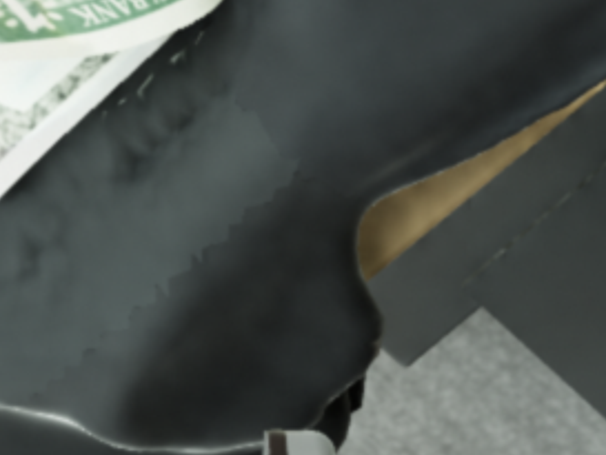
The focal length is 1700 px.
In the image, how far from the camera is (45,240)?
15.49 inches

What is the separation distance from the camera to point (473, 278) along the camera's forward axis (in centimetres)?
109.9

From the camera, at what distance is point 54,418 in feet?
1.378

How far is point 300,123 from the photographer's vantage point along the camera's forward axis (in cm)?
37.0

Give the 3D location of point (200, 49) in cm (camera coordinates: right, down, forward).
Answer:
(-2.3, -3.9, 37.5)

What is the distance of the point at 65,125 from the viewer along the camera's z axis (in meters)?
0.383

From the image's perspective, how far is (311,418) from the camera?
433 millimetres

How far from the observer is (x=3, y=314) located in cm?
39.6

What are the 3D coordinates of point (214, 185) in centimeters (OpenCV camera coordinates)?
(-2.0, -0.9, 37.8)

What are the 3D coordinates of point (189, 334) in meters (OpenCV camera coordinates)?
(-0.026, 0.025, 0.392)

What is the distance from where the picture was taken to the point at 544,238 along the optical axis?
1.085 metres

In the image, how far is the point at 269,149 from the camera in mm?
373
